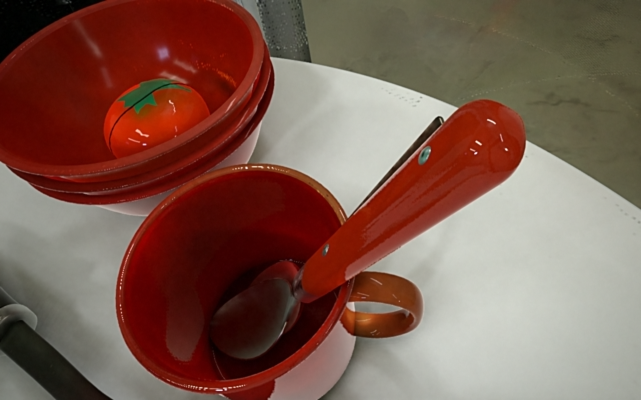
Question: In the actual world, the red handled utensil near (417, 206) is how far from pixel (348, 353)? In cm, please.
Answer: 12.1 cm

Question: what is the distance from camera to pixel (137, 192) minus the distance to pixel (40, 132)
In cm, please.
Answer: -3.9 cm

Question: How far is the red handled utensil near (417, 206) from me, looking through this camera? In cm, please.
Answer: 8.0 cm

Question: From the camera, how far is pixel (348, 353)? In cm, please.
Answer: 18.0 cm

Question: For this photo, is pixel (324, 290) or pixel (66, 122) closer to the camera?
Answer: Pixel (324, 290)

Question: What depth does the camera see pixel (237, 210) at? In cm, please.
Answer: 18.6 cm

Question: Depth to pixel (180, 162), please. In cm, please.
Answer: 19.3 cm

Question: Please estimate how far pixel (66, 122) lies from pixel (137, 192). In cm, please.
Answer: 10.5 cm

